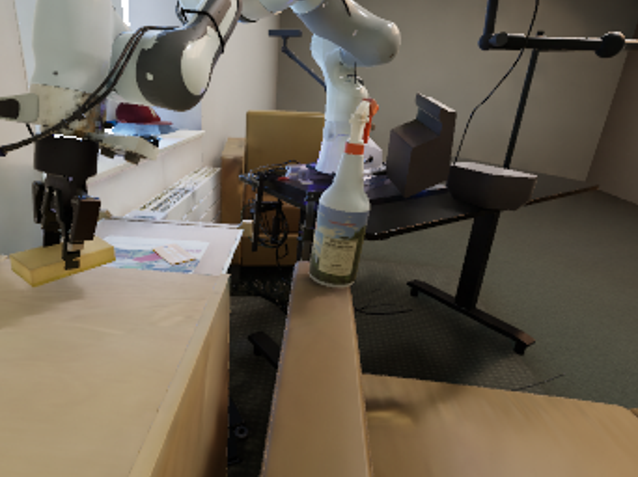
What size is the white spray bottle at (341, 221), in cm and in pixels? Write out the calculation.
True size ≈ 22.6 cm
Endpoints: (331, 286), (353, 154)
Size in pixels = √((353 − 331)² + (286 − 154)²) = 134 px
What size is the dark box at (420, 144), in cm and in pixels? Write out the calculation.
True size ≈ 26.6 cm
Endpoints: (413, 195), (427, 96)
Size in pixels = √((427 − 413)² + (195 − 96)²) = 100 px
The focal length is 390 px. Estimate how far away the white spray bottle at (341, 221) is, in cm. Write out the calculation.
Distance from the camera = focal length × true size ÷ size in pixels = 390 × 22.6 ÷ 134 = 65.8 cm
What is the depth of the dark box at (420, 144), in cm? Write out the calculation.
Distance from the camera = focal length × true size ÷ size in pixels = 390 × 26.6 ÷ 100 = 103.7 cm
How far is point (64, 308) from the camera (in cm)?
52.1
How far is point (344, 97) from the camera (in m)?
1.018
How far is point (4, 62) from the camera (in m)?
0.742
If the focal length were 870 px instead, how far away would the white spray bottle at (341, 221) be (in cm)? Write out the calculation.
Distance from the camera = focal length × true size ÷ size in pixels = 870 × 22.6 ÷ 134 = 146.7 cm
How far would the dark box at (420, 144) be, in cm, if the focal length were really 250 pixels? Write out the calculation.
Distance from the camera = focal length × true size ÷ size in pixels = 250 × 26.6 ÷ 100 = 66.5 cm
